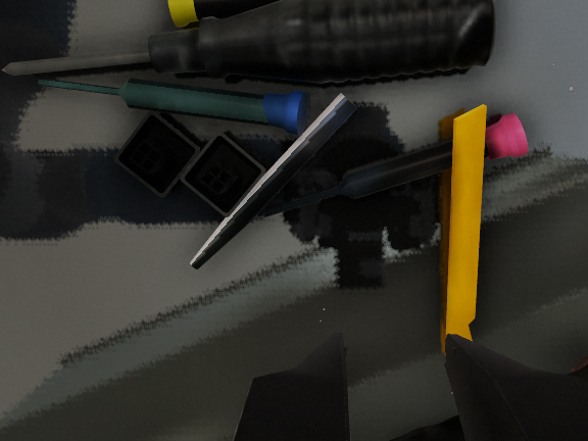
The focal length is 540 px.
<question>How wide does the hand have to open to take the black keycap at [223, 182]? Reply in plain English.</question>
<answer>1.7 centimeters or so.</answer>
